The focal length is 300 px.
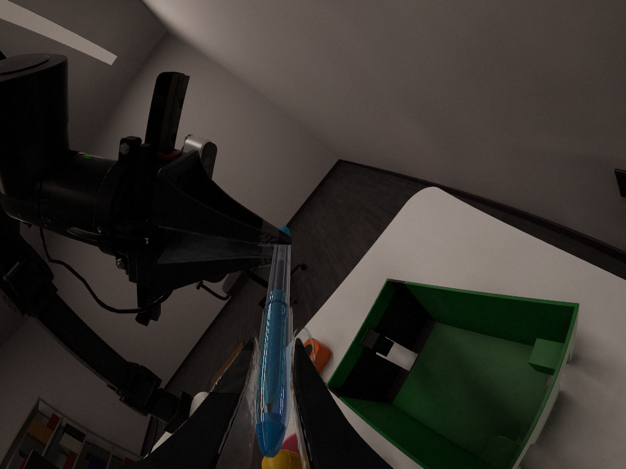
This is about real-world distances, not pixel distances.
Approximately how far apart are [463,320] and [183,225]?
0.235 meters

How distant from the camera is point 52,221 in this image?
0.130 meters

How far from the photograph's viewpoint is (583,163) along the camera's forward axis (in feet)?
1.495

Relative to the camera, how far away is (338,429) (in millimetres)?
62

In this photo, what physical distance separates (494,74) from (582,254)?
0.648m

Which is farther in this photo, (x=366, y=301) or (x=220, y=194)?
(x=366, y=301)

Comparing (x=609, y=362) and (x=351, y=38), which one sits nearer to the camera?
(x=609, y=362)

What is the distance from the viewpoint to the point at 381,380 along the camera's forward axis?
0.272 metres

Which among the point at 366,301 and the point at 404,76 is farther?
the point at 404,76

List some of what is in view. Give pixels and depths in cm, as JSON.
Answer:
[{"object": "blue pen", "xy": [282, 289], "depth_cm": 13.3}, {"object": "green crate", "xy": [443, 411], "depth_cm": 20.6}]

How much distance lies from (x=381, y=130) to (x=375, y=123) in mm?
60

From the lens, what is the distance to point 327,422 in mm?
64

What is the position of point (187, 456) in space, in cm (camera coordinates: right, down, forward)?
(-2.9, 5.1, 5.0)

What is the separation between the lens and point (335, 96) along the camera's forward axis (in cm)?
144.2

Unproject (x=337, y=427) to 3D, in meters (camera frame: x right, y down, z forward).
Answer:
(0.006, 0.048, 0.062)

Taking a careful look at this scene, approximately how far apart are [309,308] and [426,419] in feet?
6.052

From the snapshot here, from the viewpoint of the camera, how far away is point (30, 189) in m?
0.120

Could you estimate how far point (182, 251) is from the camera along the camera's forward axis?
159mm
